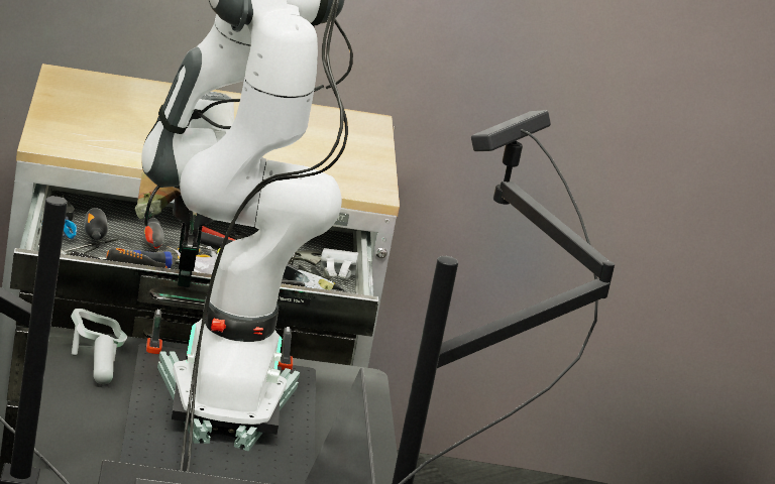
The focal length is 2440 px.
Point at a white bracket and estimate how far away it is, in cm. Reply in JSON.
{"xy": [343, 258], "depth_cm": 449.5}
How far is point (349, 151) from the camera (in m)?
4.74
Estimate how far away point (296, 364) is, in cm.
421.8
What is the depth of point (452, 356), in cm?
367.3
